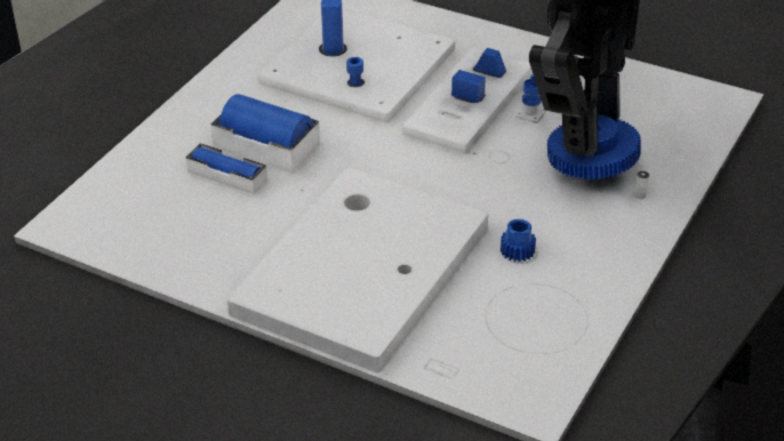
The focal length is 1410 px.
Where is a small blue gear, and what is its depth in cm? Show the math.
Location: (519, 248)
Edges: (518, 219), (518, 260)
Apparent size = 260 − 219 = 41 px
Real size ≈ 2.6 cm
Distance from the camera = focal length × real size ÷ apparent size = 1410 × 2.6 ÷ 41 = 89.4 cm
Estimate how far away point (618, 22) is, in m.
0.89
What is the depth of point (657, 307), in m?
0.87
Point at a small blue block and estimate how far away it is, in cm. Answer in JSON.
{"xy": [492, 66], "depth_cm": 103.4}
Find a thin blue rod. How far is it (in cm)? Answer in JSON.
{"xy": [232, 165], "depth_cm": 95.5}
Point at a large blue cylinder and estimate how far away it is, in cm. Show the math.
Location: (255, 117)
Edges: (222, 109), (302, 134)
Apparent size = √((302 − 222)² + (134 − 109)²) = 84 px
Real size ≈ 5.9 cm
Distance from the camera = focal length × real size ÷ apparent size = 1410 × 5.9 ÷ 84 = 99.0 cm
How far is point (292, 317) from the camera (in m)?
0.84
